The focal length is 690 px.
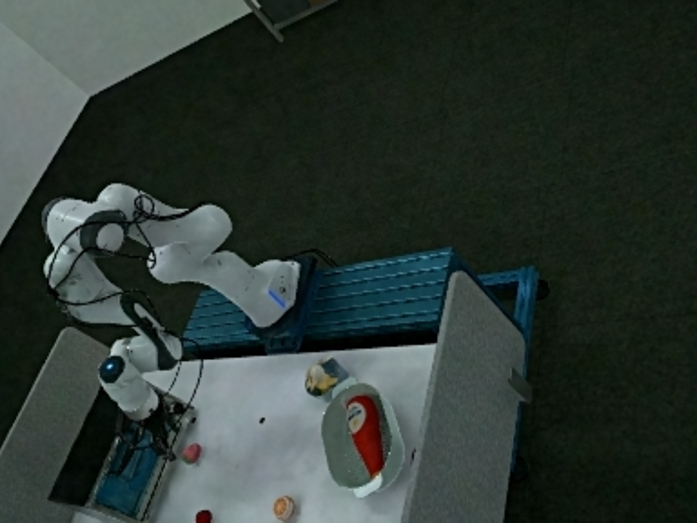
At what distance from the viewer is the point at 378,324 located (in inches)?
73.52

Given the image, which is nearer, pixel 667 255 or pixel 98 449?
pixel 98 449

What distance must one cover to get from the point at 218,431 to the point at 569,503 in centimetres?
101.3

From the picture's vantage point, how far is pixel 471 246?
8.680 feet

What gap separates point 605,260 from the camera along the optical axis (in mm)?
2241

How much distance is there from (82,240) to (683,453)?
1.568 m

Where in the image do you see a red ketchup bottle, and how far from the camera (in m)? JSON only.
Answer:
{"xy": [360, 407], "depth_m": 1.627}

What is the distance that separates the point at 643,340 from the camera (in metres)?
2.010

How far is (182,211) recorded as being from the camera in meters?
1.749

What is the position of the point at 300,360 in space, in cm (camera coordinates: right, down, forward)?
(-13.8, 28.5, 197.8)

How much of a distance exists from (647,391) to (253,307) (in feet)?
3.724

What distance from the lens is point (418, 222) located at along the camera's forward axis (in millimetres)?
2909

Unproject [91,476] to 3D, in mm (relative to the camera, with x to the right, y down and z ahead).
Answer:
(-713, 597, 1915)

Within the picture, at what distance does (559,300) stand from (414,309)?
689mm

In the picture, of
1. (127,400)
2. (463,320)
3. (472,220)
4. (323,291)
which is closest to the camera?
(463,320)

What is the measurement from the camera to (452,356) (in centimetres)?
128.8

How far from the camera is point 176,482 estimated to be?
2.010m

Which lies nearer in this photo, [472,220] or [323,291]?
[323,291]
